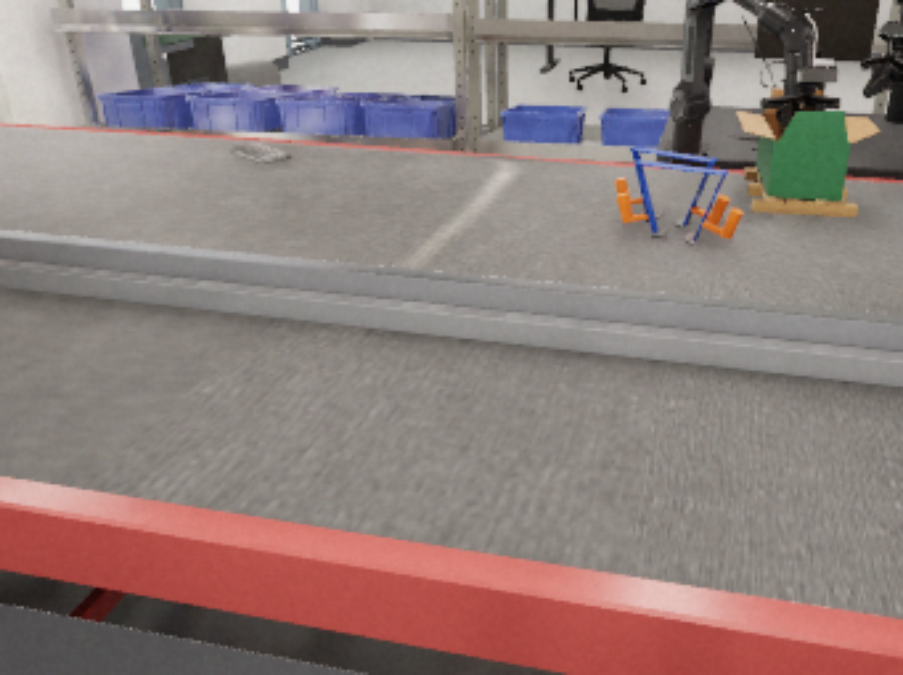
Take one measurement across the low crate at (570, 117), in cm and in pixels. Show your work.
Real size ≈ 36.8 cm
Opposite edges: (503, 122), (582, 125)
Size in pixels = √((582 − 503)² + (125 − 122)²) = 79 px
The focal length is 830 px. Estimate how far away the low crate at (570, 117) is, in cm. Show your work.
Distance from the camera = focal length × real size / size in pixels = 830 × 36.8 / 79 = 386.6 cm
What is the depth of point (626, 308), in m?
1.102
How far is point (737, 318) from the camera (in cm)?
107.3
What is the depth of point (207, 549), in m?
0.802
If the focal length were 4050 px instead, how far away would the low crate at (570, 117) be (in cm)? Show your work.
Distance from the camera = focal length × real size / size in pixels = 4050 × 36.8 / 79 = 1886.6 cm
